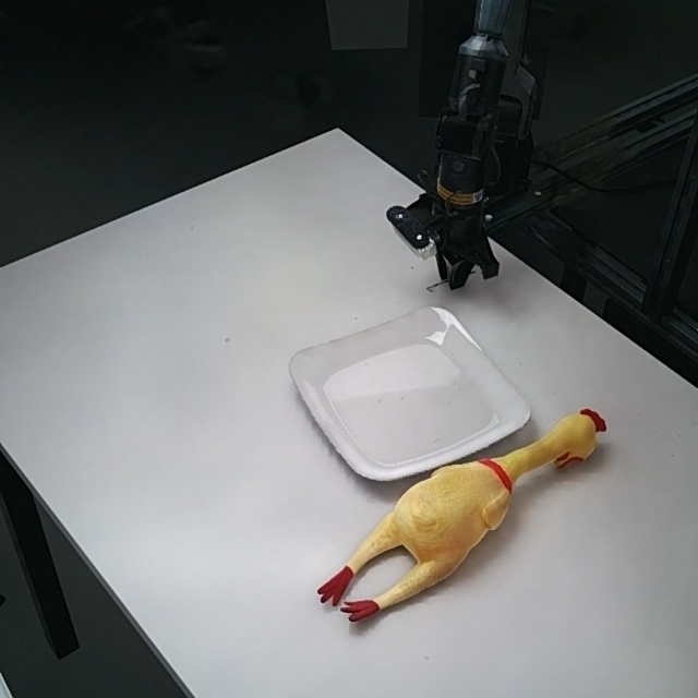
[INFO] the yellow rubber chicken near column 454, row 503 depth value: 1.09m
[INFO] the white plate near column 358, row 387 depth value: 1.29m
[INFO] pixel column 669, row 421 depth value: 1.26m
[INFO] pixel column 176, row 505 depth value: 1.17m
